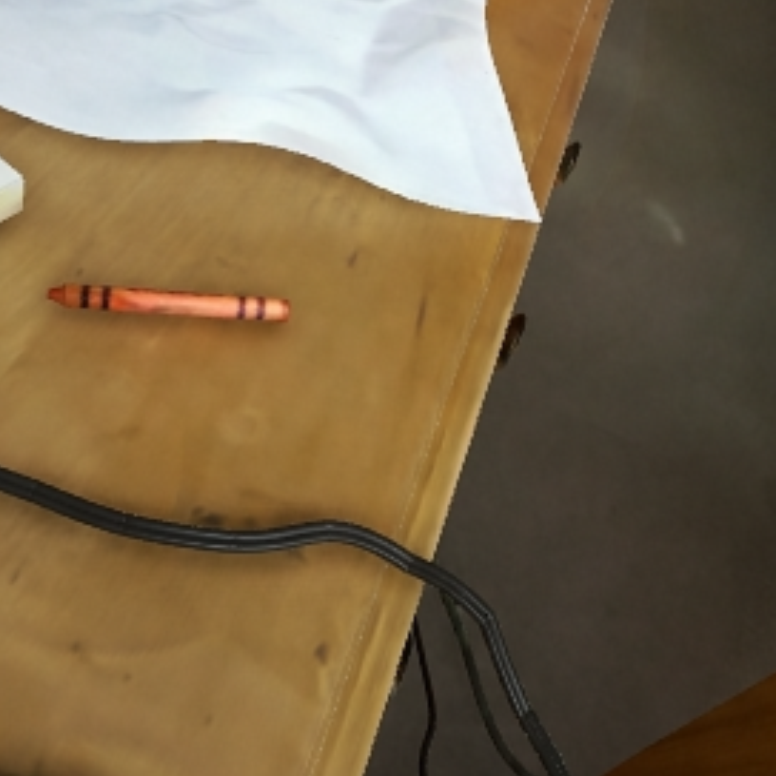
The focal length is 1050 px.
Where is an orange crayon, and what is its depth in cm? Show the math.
Location: (212, 303)
Edges: (48, 294), (290, 311)
Size in the image = √((290 − 48)² + (311 − 294)²) = 243 px
Actual size ≈ 7.9 cm
Distance from the camera = focal length × actual size ÷ size in the image = 1050 × 7.9 ÷ 243 = 34.1 cm
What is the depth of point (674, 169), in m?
1.916
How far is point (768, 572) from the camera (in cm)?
132.3
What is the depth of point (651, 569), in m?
1.273
